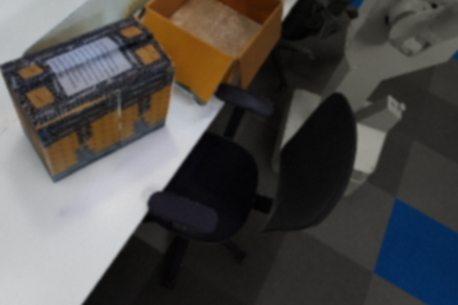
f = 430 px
The taped brown carton at (102, 75) is roughly 0.51m across.
Relative to the camera, the taped brown carton at (102, 75) sits at a depth of 1.32m.
